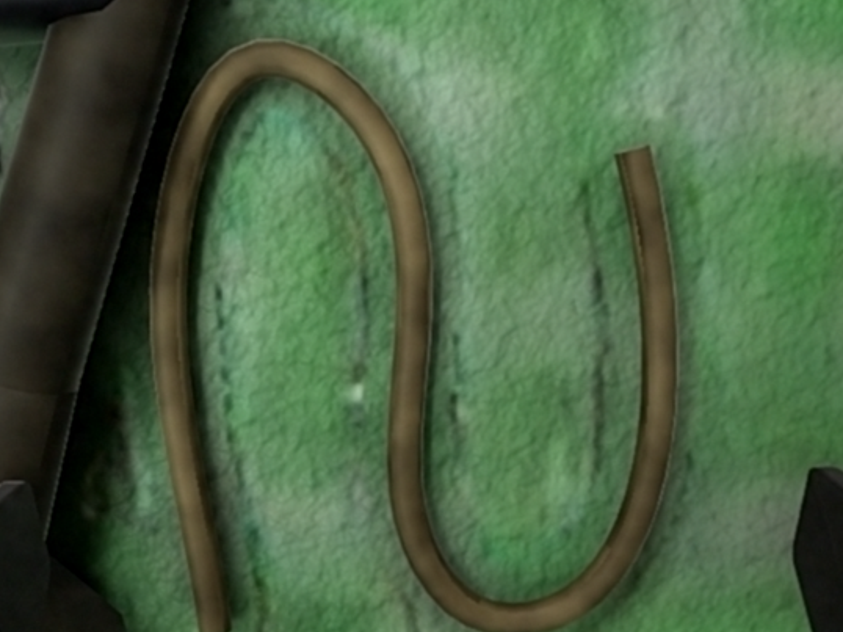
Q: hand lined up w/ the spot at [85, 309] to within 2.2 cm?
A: no
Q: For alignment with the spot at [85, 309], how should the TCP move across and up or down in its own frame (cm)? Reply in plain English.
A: It's 4.4 cm left and 1.3 cm up in the gripper's frame.
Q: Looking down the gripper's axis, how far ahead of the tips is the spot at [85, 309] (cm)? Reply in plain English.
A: It's 2.6 cm.
